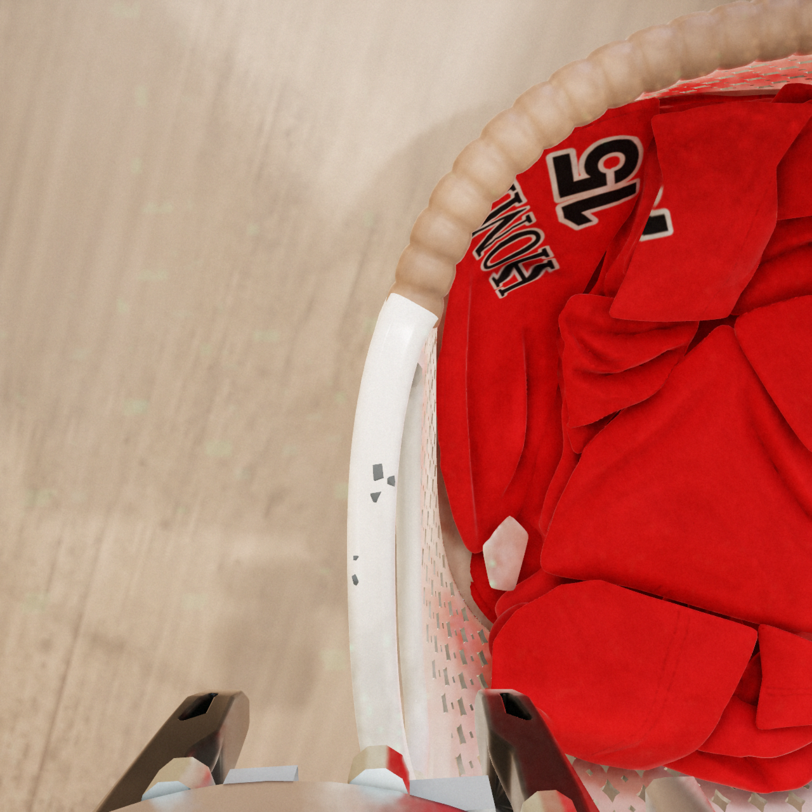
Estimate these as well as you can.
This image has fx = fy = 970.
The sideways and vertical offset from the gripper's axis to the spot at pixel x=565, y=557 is 5.7cm right and 1.0cm up.
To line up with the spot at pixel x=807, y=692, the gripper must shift right.
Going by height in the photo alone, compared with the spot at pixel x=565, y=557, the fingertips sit lower.
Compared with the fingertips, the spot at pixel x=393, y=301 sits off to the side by 0.6cm right.
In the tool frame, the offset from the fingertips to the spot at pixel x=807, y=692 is 12.3cm right, 2.5cm down and 9.8cm forward.
